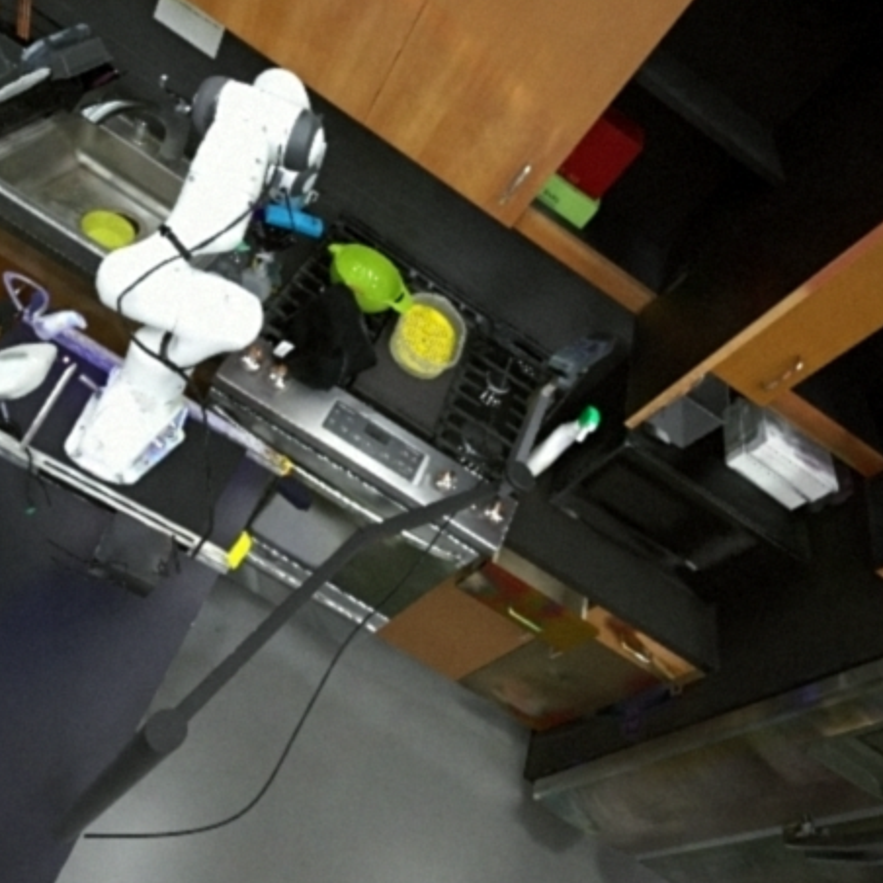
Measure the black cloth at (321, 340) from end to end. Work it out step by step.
Actual span ≈ 22.2 cm
Endpoints: (271, 358), (365, 325)
Apparent span = √((365 − 271)² + (358 − 325)²) = 100 px
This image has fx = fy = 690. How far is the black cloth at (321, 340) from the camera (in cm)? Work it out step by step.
Distance = focal length × actual span ÷ apparent span = 690 × 22.2 ÷ 100 = 153.2 cm
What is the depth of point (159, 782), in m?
1.786
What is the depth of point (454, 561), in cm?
167.3
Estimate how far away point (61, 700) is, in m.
1.022
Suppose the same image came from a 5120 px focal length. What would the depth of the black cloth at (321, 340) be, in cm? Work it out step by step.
Distance = focal length × actual span ÷ apparent span = 5120 × 22.2 ÷ 100 = 1136.6 cm
